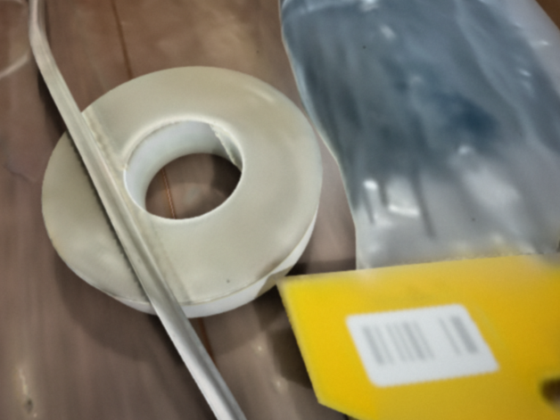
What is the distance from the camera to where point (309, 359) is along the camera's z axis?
0.10m

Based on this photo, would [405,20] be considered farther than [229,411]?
Yes

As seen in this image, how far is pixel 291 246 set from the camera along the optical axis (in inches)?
4.36

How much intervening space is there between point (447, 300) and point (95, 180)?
0.11 m

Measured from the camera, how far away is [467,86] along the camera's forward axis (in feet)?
0.44

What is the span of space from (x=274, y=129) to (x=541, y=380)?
0.11m

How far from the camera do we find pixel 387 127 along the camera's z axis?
0.13m

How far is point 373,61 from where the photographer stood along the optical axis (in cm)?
13.6

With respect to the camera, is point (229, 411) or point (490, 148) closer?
point (229, 411)

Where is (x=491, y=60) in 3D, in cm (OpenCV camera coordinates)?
(8.4, -6.0, 14.8)

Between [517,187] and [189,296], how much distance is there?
0.11m

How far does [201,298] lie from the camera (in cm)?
10.4

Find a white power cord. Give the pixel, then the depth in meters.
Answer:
[210, 374], 0.095 meters

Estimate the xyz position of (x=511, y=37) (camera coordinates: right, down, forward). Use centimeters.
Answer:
(9.8, -7.3, 15.6)

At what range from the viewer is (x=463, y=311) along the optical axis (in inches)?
4.18

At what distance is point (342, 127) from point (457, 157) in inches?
1.55

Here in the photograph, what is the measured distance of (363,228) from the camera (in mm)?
122

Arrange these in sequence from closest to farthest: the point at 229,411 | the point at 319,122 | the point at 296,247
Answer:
the point at 229,411, the point at 296,247, the point at 319,122
